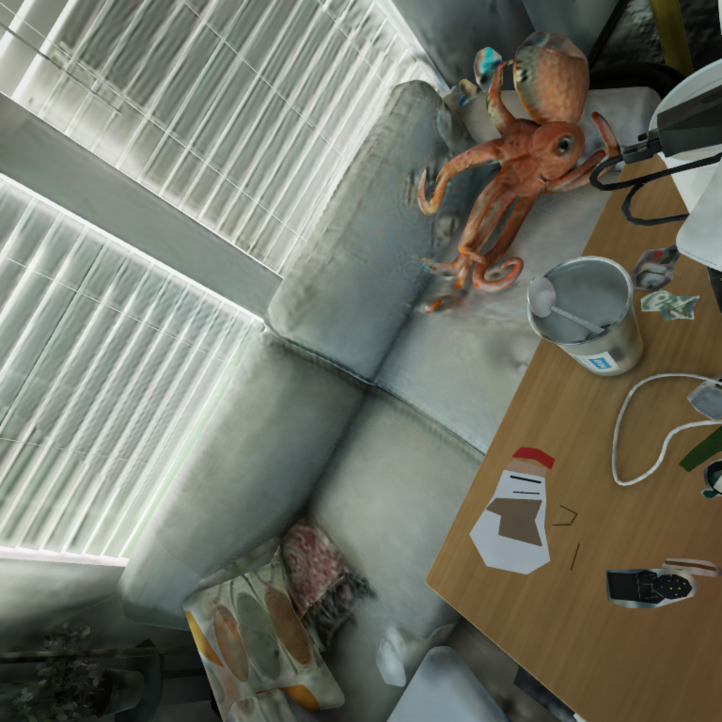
From where the camera sits, does the white cable seen at (661,458) lie nearer than the metal spoon seen at (543,306)?
1. Yes
2. No
=> 1. Yes
Quick one: depth of the cushion seen at (279,652)?
1. 231.9 centimeters
2. 956.4 centimeters
3. 114.2 centimeters
4. 471.0 centimeters
=> 3. 114.2 centimeters
Distance, the white cable seen at (661,458) to the metal spoon seen at (543,306)?
1. 8.5 centimeters
2. 12.1 centimeters
3. 17.4 centimeters
4. 5.9 centimeters
=> 3. 17.4 centimeters
How far away from the viewer does the spot at pixel (533,645) sit?
1. 75.2 centimeters
2. 124.2 centimeters
3. 45.6 centimeters
4. 205.0 centimeters
=> 3. 45.6 centimeters
Which is farther out, the spot at pixel (599,713) or the spot at pixel (172,488)?
1. the spot at pixel (172,488)
2. the spot at pixel (599,713)
=> 1. the spot at pixel (172,488)
Tell me which of the spot at pixel (288,657) and the spot at pixel (431,333) is more distant from the lens.
1. the spot at pixel (431,333)
2. the spot at pixel (288,657)
=> 1. the spot at pixel (431,333)
